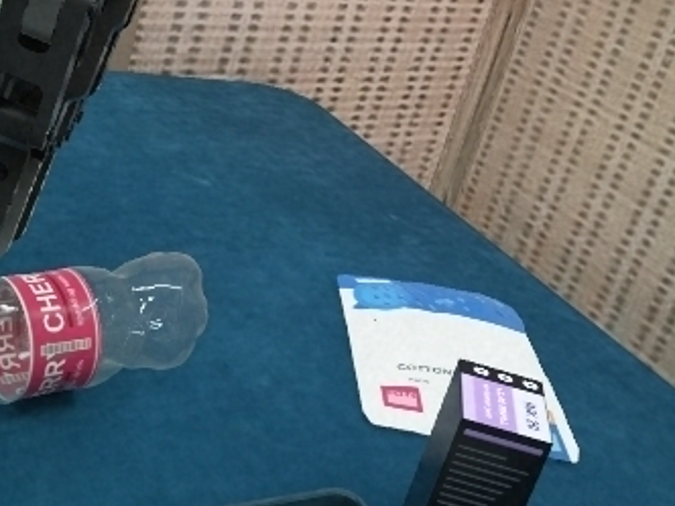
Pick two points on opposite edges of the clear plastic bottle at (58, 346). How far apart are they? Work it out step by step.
Physical size ~ 5.7 cm
Opposite edges: (48, 272), (65, 390)
Size in pixels = sqrt((65 - 48)**2 + (390 - 272)**2) = 119 px
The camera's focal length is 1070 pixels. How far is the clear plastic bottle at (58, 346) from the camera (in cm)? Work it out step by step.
Distance = focal length * physical size / size in pixels = 1070 * 5.7 / 119 = 51.3 cm
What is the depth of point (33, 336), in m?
0.486
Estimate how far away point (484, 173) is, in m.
1.194
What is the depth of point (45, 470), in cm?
48.0
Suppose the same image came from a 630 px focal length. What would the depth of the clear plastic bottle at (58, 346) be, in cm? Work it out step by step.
Distance = focal length * physical size / size in pixels = 630 * 5.7 / 119 = 30.2 cm
